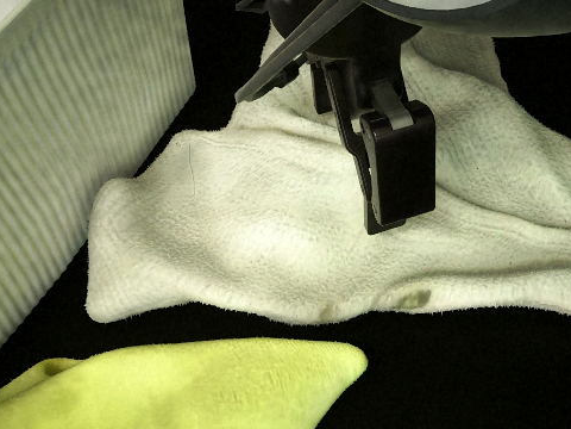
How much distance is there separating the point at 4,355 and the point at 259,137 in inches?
7.44

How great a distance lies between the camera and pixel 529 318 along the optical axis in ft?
1.300

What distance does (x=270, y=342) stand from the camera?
14.80 inches

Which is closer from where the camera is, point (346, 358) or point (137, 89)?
point (346, 358)

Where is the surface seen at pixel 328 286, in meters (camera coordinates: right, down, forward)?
(0.024, 0.039, 0.406)

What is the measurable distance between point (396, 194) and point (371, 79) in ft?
0.172

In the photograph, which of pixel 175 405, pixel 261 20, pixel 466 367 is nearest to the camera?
pixel 175 405

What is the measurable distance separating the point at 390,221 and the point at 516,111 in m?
0.145

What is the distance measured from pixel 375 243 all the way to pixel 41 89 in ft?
0.634

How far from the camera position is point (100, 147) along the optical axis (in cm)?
41.2

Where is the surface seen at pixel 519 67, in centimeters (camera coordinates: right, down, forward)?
(15.6, -9.8, 49.7)

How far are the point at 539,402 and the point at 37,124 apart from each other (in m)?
0.280

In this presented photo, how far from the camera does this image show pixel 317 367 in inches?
14.29

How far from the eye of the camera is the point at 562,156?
17.08 inches

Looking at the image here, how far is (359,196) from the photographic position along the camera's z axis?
423 millimetres

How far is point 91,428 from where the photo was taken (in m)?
0.370

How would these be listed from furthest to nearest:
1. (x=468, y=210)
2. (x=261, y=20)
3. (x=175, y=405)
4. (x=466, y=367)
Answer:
(x=261, y=20)
(x=468, y=210)
(x=466, y=367)
(x=175, y=405)

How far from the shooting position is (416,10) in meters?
0.145

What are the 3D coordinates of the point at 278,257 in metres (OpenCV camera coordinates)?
(-0.004, 0.024, 0.410)

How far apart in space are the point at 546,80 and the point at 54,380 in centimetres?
35.2

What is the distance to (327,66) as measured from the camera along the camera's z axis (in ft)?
1.143

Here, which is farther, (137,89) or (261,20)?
(261,20)

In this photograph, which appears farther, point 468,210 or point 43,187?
point 468,210
